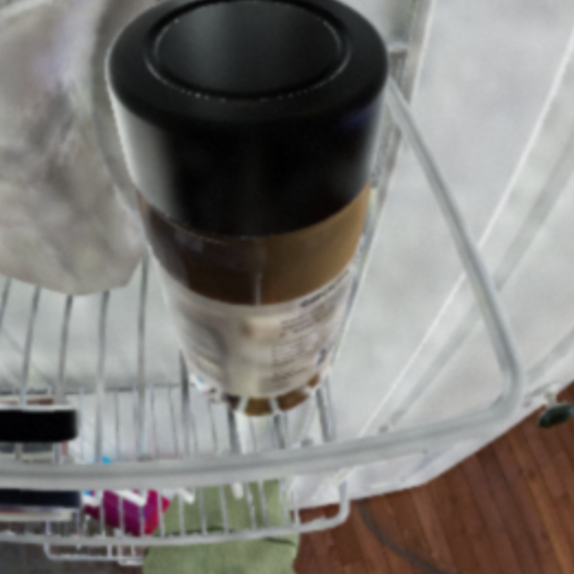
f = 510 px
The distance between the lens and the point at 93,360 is 32 centimeters.
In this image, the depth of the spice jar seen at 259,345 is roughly 10 centimeters.
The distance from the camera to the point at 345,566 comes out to 121 centimeters.
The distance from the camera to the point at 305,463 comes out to 8 centimeters.
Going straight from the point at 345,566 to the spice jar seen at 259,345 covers 134 centimeters.
